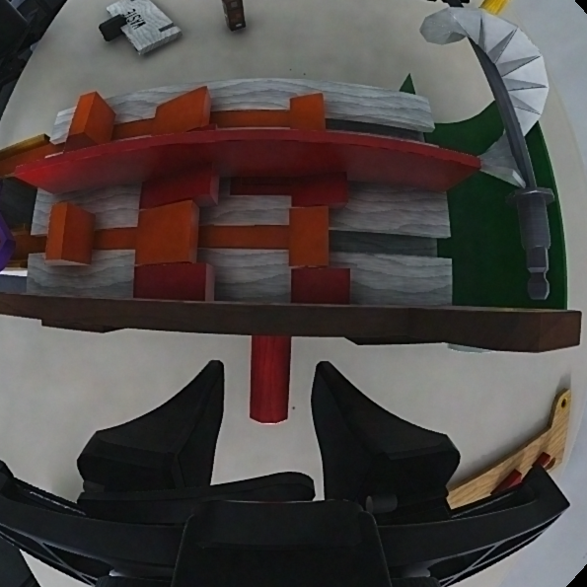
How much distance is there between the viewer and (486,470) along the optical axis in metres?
0.19

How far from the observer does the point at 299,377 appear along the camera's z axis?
0.18 meters

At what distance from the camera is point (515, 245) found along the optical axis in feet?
0.41

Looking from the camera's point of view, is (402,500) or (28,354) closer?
(402,500)

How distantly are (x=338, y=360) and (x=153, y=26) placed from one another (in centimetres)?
33.6

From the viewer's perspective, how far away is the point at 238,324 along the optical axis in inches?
2.55

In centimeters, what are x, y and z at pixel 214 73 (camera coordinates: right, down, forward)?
(-5.9, -17.7, 18.3)

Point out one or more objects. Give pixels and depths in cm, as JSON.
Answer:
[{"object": "brown wall", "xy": [513, 331], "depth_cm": 4.2}, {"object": "divider", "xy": [317, 165], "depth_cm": 8.8}, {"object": "red-handled rod", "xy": [274, 408], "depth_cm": 11.1}, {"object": "auger", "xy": [506, 65], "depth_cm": 7.5}, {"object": "orange bar", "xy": [76, 232], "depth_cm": 8.1}]

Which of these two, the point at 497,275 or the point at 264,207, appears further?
the point at 497,275

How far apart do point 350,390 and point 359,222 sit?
0.187 feet

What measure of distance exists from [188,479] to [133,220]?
0.09 m

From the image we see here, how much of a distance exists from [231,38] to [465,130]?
0.20 m

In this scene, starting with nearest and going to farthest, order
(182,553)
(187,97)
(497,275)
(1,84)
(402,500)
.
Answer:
(182,553) → (402,500) → (187,97) → (497,275) → (1,84)

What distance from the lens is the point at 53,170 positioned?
7.1cm

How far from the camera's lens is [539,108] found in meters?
0.08

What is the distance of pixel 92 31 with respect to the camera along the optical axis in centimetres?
17.5

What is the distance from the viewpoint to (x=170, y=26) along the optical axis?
176mm

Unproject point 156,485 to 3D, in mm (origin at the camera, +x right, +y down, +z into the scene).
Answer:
(-27, 40, 46)
